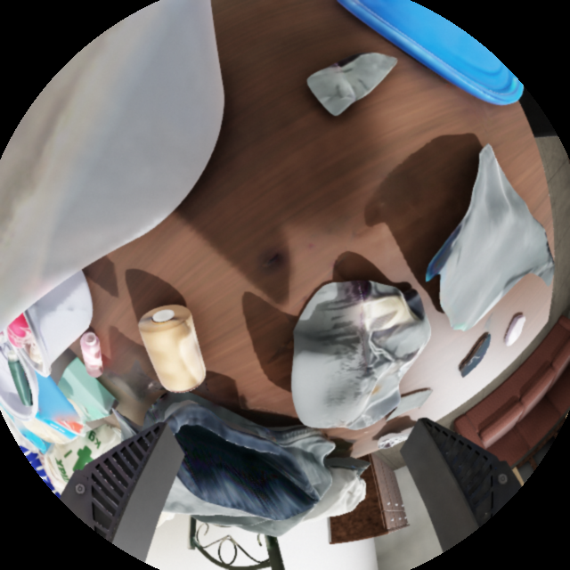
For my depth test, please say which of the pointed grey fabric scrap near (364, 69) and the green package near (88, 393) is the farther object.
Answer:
the green package
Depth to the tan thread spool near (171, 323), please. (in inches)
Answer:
4.0 inches
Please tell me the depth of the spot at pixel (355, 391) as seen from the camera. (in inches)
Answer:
4.4 inches
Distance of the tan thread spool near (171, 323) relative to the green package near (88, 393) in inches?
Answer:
7.6 inches
